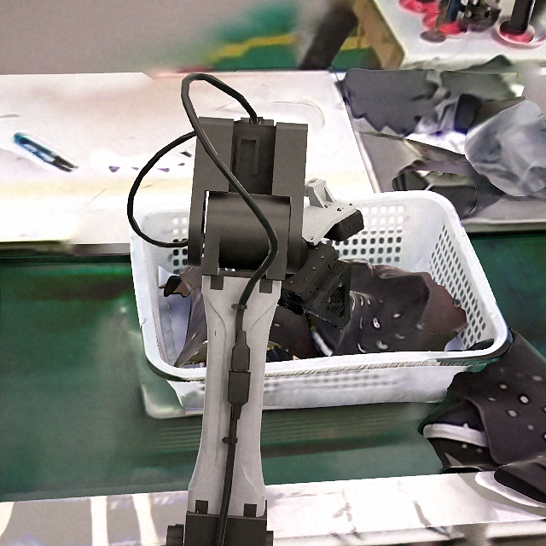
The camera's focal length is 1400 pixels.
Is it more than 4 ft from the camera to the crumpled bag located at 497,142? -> yes
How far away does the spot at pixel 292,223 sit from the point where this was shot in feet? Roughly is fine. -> 4 ft
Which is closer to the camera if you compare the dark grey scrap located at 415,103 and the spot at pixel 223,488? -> the spot at pixel 223,488
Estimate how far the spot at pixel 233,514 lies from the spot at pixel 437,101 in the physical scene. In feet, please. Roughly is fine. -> 3 ft
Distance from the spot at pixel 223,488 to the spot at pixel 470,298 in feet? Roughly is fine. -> 2 ft
